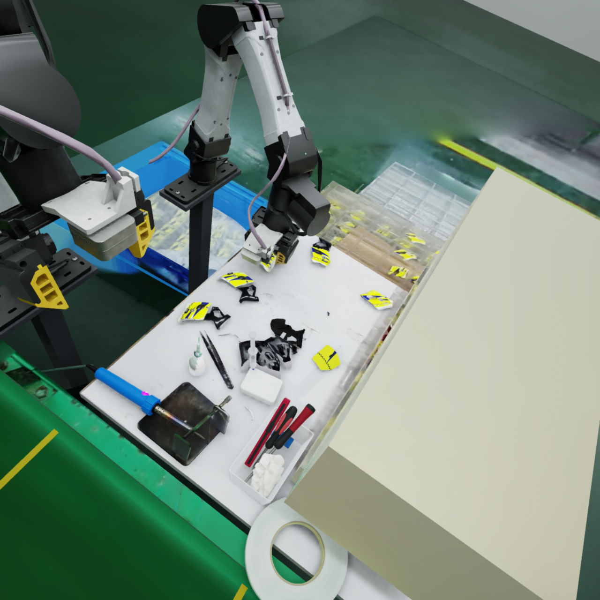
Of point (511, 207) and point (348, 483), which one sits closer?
point (348, 483)

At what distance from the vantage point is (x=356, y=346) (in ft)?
2.859

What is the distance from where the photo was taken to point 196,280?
1320mm

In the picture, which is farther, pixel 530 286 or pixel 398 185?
pixel 398 185

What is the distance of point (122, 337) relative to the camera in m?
1.604

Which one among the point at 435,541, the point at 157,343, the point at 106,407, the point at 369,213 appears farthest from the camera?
the point at 369,213

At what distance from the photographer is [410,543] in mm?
424

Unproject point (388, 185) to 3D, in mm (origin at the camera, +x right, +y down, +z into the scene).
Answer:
(355, -459, 1724)

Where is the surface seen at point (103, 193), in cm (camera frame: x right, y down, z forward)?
(-16.7, -9.1, 36.6)

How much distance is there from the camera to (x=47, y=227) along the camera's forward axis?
1.648m

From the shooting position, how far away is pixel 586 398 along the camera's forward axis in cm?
48.8

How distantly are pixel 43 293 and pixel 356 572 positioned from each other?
0.565 metres

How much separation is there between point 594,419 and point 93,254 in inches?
21.24

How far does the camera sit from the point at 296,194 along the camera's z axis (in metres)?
0.761

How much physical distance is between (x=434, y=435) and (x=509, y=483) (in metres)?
0.080

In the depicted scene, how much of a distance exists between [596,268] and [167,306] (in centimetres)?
138.3

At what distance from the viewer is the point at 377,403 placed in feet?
1.400
